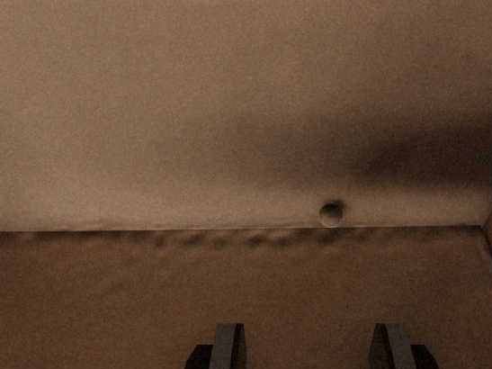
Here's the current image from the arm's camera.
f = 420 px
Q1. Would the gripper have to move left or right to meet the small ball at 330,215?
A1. right

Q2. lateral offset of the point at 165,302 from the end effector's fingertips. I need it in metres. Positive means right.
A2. -0.055

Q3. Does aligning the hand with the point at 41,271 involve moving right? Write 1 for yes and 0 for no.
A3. 0

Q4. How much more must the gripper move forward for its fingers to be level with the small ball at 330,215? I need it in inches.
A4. 2.6

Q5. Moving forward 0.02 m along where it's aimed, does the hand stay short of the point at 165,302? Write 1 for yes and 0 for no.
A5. 1

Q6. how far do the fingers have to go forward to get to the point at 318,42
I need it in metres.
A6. 0.066

